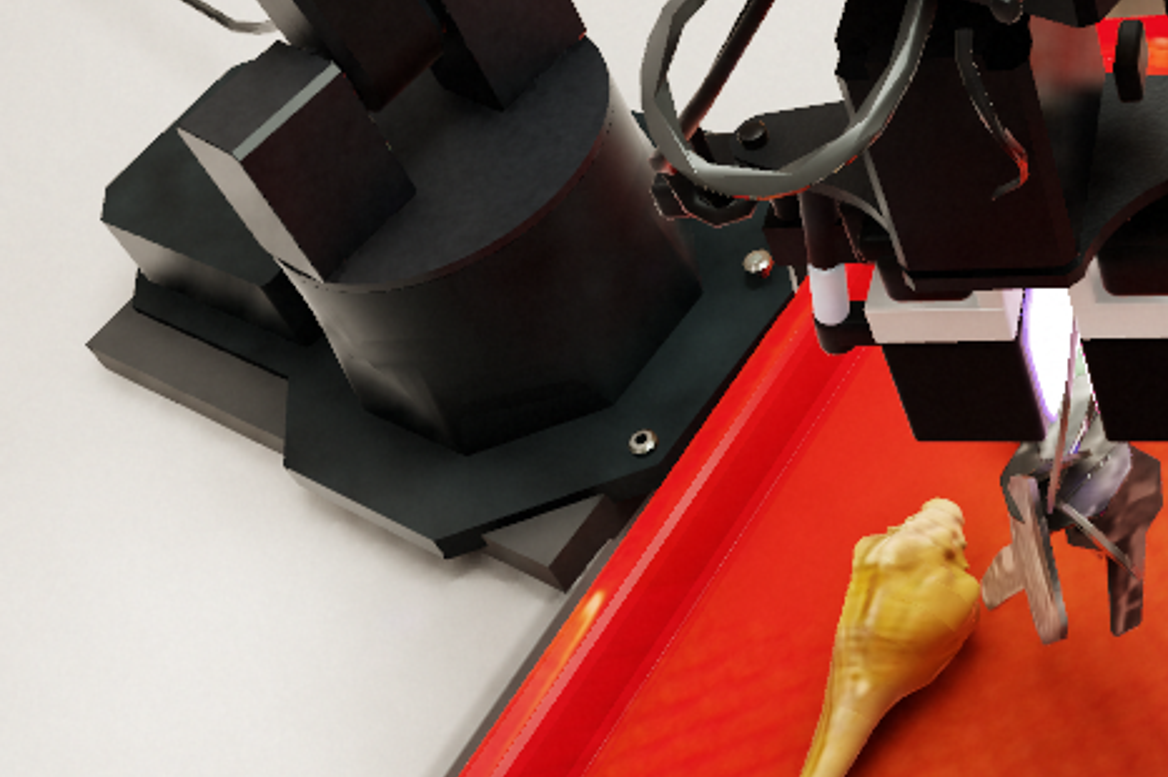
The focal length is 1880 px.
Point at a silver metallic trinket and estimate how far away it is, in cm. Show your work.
Location: (1079, 492)
Opposite edges: (1003, 472), (1162, 500)
Apparent size = √((1162 − 1003)² + (500 − 472)²) = 161 px
Real size ≈ 3.3 cm
Distance from the camera = focal length × real size ÷ apparent size = 1880 × 3.3 ÷ 161 = 38.5 cm
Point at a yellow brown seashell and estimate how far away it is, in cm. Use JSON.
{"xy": [883, 610], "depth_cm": 42.5}
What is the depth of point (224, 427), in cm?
57.3
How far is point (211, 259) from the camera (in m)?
0.561
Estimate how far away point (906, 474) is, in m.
0.485
